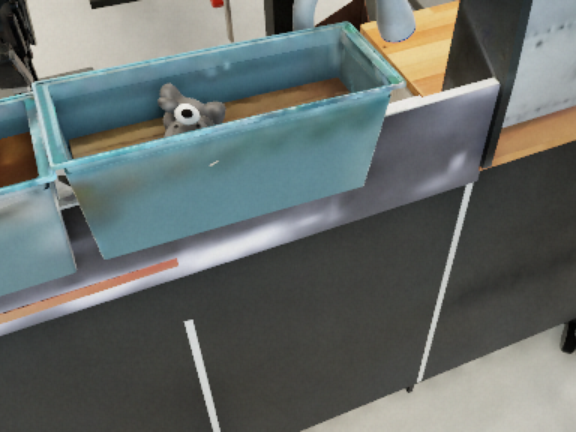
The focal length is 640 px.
Depth comparison of the teal planter box at column 285, row 141 and the point at column 104, row 333: the farther is the point at column 104, row 333.
Depth comparison of the point at column 71, row 6 and the point at column 9, row 90: the farther is the point at column 71, row 6.
Depth comparison of the point at column 437, row 348 and the faucet spout at column 404, row 21: the farther is the point at column 437, row 348.
Depth comparison of the point at column 389, row 201 and the point at column 98, row 87: the farther is the point at column 389, row 201.
